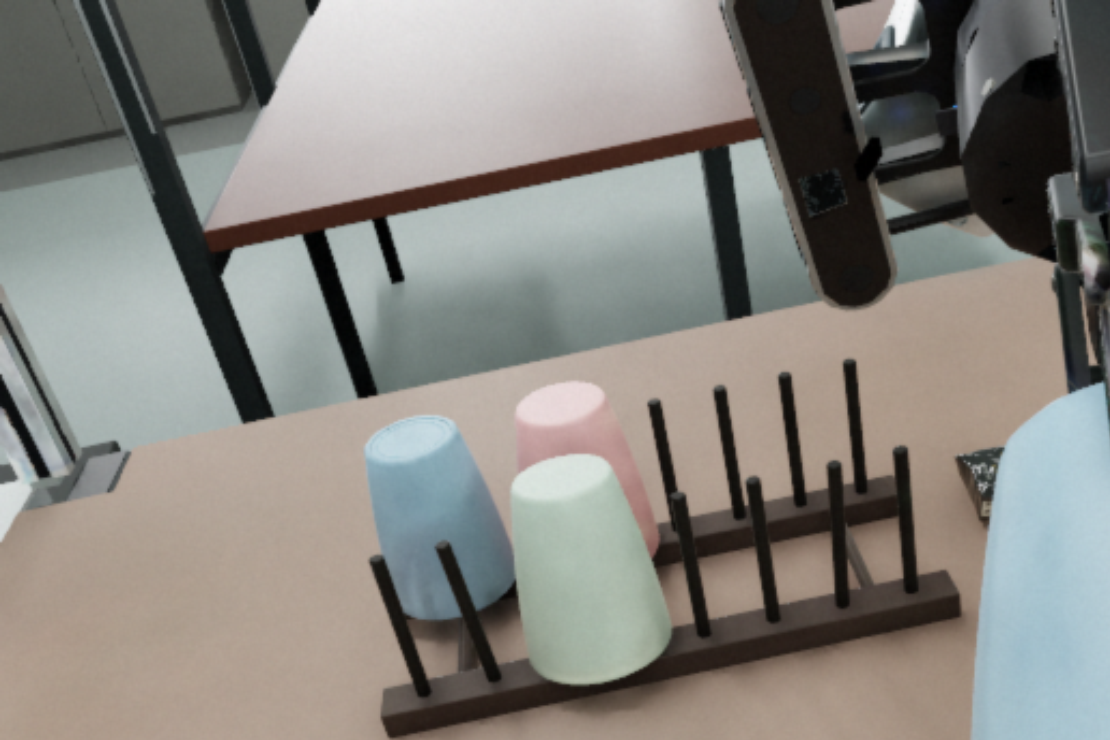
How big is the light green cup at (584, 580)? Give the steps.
True size ≈ 12.0 cm
Edges: (554, 458), (609, 679)
Apparent size = √((609 - 554)² + (679 - 458)²) = 228 px
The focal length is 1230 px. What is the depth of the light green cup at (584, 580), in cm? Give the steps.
Distance = focal length × true size / apparent size = 1230 × 12.0 / 228 = 64.7 cm
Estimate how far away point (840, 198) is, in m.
0.377
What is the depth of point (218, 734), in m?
0.701
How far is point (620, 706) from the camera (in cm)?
66.7
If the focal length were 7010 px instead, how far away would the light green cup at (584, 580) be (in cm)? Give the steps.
Distance = focal length × true size / apparent size = 7010 × 12.0 / 228 = 368.9 cm
